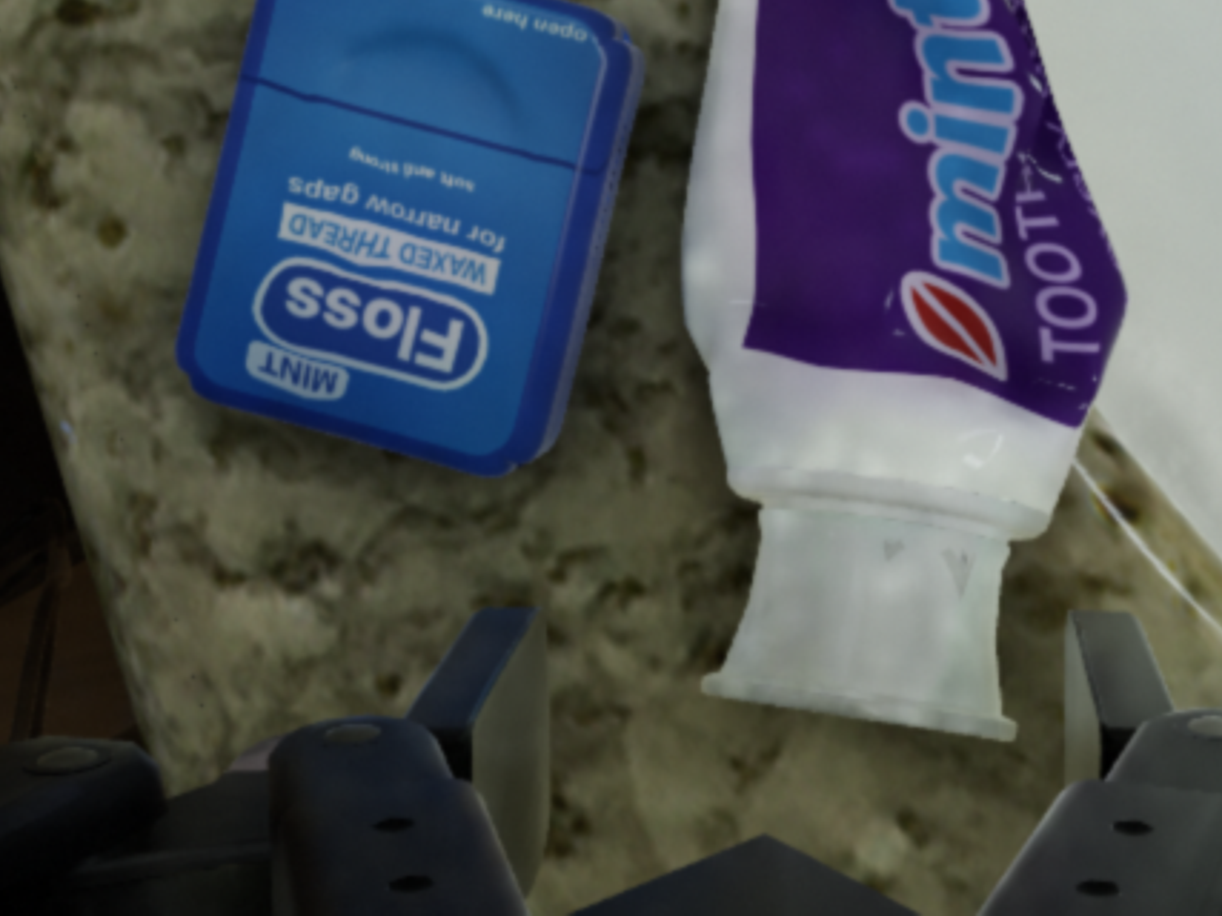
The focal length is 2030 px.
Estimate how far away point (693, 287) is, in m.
0.217
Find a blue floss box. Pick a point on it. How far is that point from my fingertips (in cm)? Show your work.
Where the fingertips would meet: at (808, 707), depth ≈ 19.4 cm
Blue floss box: at (390, 201), depth ≈ 20.7 cm
Ahead = object depth - fingertip depth = 20.7 - 19.4 = 1.3 cm
Right of the fingertips ≈ -4.3 cm
Down from the fingertips ≈ -4.9 cm
Total distance = √(ahead² + right² + down²) = √(1.3² + (-4.3)² + (-4.9)²) = 6.6 cm
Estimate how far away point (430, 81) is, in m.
0.207
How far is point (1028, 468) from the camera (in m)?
0.198
